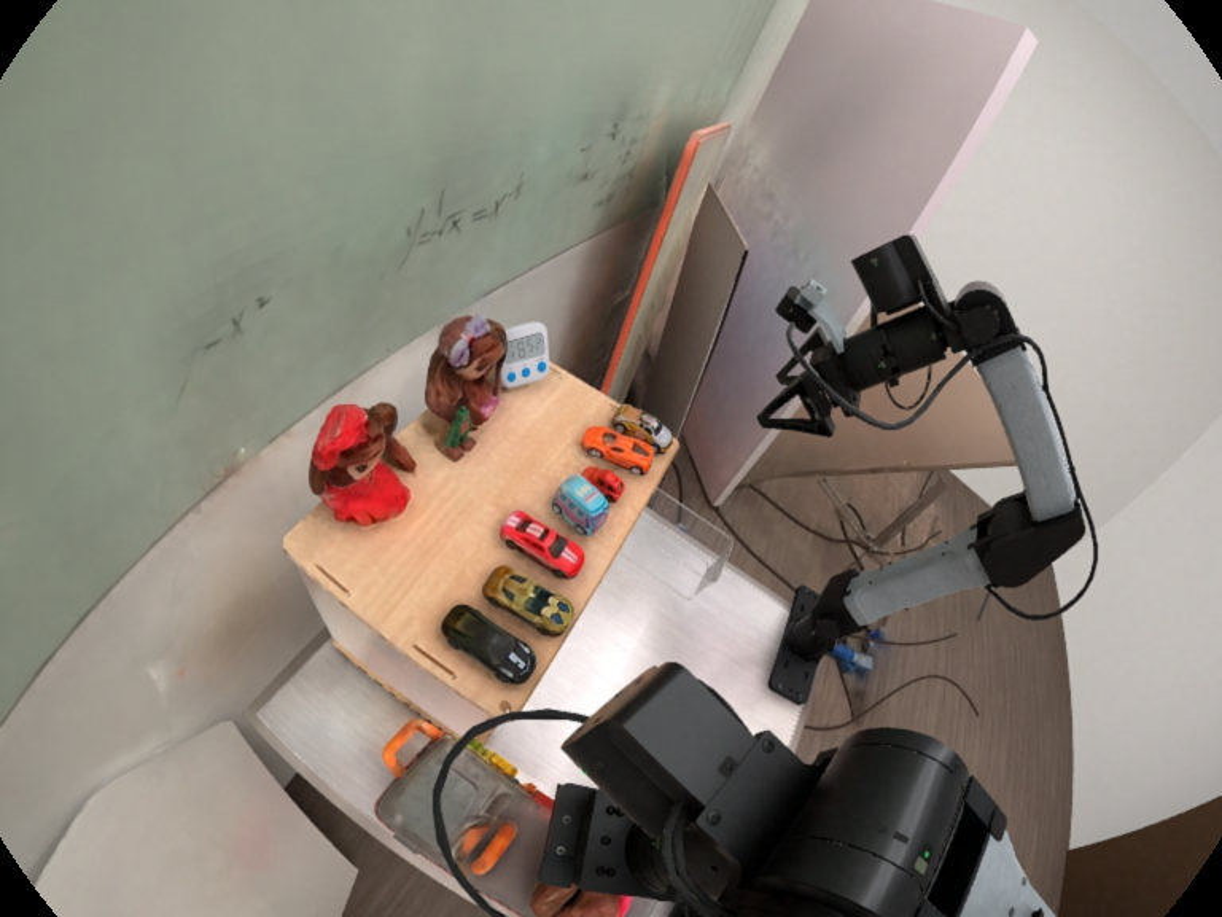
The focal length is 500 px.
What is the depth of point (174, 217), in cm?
21.4
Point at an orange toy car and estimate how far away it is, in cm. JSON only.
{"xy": [594, 441], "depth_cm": 45.5}
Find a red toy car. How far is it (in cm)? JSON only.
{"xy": [541, 550], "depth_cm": 36.2}
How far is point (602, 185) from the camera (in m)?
0.851
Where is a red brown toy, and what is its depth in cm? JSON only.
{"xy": [357, 492], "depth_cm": 33.3}
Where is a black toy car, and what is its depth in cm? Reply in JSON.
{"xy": [494, 656], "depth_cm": 29.8}
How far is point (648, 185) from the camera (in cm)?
107.9
